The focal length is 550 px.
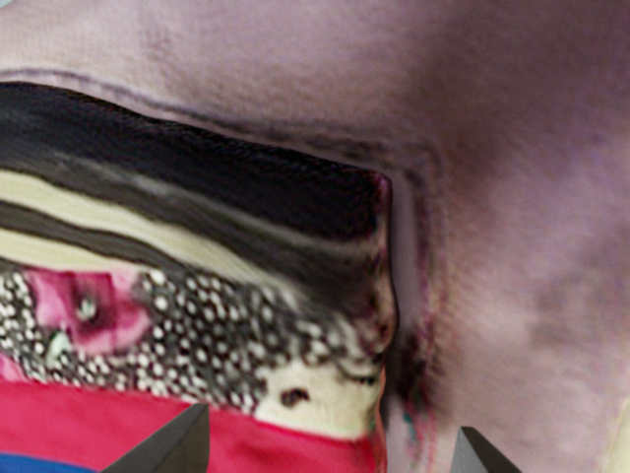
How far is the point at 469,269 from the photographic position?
0.12 m

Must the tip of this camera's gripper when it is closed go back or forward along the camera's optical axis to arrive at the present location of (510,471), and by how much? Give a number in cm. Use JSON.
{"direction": "back", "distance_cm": 2.5}

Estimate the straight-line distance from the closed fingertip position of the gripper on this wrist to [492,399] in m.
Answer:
0.04

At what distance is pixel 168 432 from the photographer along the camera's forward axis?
3.70 inches

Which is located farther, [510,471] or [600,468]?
[600,468]

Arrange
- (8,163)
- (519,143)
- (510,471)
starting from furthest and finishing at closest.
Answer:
(8,163) > (519,143) > (510,471)

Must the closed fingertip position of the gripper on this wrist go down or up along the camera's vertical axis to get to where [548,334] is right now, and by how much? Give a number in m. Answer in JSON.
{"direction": "up", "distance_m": 0.020}

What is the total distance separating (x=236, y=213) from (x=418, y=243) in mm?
43

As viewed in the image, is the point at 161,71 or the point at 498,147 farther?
the point at 161,71

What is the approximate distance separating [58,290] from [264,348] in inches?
3.13

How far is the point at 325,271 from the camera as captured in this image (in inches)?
4.62

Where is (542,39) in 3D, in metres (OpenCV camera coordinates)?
(0.042, -0.036, 0.102)

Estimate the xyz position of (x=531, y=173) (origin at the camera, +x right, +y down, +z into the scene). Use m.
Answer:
(0.043, -0.013, 0.111)

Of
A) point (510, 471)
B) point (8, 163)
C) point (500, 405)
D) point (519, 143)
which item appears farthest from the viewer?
point (8, 163)

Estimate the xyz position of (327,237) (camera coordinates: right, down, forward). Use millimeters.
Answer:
(3, 0, 115)

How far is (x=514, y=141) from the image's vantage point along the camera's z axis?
11.0 centimetres

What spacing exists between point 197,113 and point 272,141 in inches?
0.91

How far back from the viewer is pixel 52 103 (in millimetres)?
159

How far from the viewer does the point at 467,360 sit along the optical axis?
13.1 cm

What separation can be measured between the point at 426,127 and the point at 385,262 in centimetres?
3.0

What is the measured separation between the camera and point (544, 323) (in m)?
0.12

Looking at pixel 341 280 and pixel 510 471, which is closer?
pixel 510 471

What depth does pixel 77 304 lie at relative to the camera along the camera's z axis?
0.573 feet

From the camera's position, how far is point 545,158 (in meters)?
0.11

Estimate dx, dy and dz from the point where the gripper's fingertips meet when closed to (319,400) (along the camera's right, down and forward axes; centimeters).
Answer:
(-0.2, -0.2, 1.9)

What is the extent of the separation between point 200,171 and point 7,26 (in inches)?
3.35
